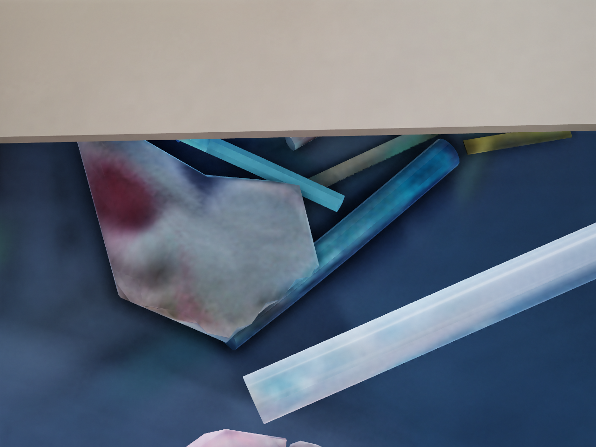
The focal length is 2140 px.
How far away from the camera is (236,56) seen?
528mm

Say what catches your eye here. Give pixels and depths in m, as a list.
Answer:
- flat grey-white polygon [166, 214]: 0.548 m
- light blue stick [223, 153]: 0.566 m
- teal pen [366, 221]: 0.563 m

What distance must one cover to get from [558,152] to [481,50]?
0.082 m

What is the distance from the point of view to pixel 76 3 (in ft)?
1.800

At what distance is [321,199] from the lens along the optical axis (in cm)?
56.3

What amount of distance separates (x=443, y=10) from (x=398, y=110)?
3.2 centimetres

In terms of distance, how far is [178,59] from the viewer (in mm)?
531

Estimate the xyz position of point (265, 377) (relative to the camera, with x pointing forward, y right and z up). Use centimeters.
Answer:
(44.1, -0.7, -3.2)

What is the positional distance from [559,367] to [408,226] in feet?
0.184

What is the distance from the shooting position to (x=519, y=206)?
0.580 m

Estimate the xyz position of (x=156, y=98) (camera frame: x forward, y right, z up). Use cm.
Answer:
(52.5, -3.5, 3.1)

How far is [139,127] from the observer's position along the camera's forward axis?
52.0cm

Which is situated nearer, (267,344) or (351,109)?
(351,109)

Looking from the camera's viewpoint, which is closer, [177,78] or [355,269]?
[177,78]

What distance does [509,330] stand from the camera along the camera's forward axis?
1.835 ft

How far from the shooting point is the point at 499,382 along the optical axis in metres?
0.551

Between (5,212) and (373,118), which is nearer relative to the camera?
(373,118)

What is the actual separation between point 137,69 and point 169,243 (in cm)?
4.6
